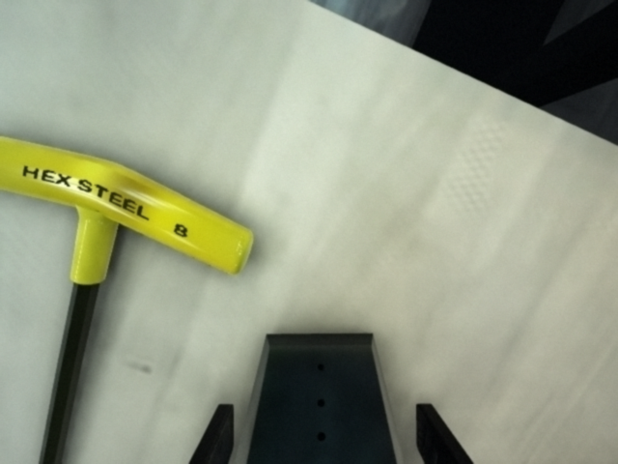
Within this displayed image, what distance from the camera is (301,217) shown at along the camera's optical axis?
11.4 centimetres

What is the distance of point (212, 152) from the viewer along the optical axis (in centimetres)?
10.9

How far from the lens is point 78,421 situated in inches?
5.16

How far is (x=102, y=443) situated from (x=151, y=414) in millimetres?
34

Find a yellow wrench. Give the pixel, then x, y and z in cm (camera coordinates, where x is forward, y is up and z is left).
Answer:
(107, 188), at (9.3, 1.7, 7.9)

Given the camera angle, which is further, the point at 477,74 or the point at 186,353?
the point at 477,74

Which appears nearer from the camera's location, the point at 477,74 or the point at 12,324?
the point at 12,324

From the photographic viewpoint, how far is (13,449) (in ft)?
0.438

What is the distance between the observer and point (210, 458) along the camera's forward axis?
8.6 centimetres

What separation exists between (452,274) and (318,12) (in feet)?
0.437

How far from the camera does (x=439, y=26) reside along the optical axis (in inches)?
27.71

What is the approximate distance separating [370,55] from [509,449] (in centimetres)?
21.9

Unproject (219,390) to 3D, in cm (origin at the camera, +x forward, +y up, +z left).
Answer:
(12.8, -8.5, 4.8)

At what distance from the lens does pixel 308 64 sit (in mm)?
104

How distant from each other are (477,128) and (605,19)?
46.9 centimetres

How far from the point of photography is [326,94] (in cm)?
10.5

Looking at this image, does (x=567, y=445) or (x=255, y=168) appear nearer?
(x=255, y=168)

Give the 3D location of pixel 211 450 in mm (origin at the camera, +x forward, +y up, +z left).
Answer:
(88, -80, 36)
